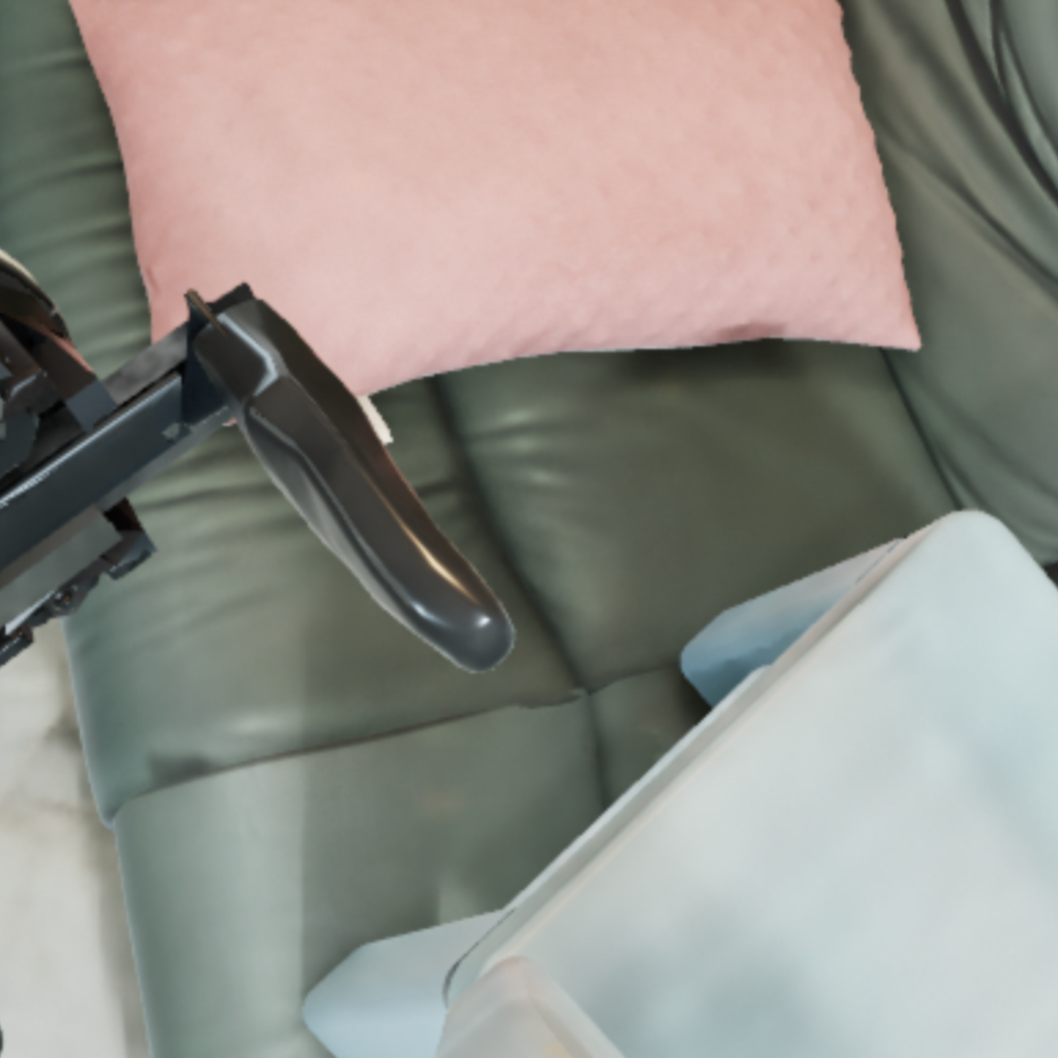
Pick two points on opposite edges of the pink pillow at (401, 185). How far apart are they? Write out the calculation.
Real size ≈ 41.3 cm
Edge pixels: (132, 232), (862, 106)
Apparent size = √((862 - 132)² + (232 - 106)²) = 741 px
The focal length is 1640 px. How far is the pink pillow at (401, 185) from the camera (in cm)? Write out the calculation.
Depth = focal length · real size / apparent size = 1640 · 41.3 / 741 = 91.4 cm
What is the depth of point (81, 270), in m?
0.882
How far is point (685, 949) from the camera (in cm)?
59.1
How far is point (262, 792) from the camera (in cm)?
84.1
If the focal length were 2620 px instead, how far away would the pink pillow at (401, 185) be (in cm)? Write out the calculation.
Depth = focal length · real size / apparent size = 2620 · 41.3 / 741 = 146.0 cm
